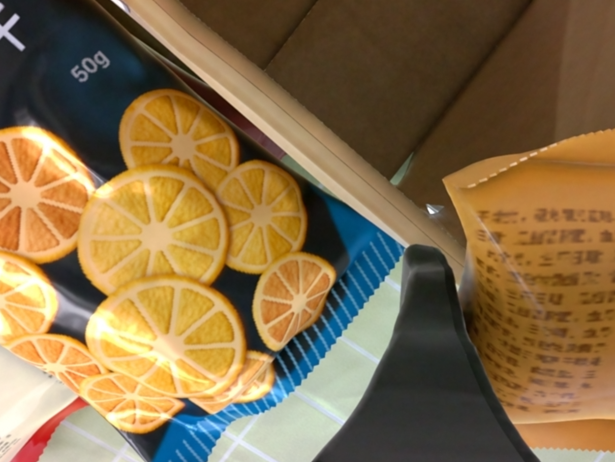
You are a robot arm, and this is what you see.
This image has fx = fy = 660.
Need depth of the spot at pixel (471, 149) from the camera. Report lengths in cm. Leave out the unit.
27.0
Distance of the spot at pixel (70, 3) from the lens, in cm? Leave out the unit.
22.7
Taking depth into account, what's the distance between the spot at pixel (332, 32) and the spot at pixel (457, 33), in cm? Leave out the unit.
6.2
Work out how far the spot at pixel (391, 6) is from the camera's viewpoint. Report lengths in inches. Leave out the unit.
12.3
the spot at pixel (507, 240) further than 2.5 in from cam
yep
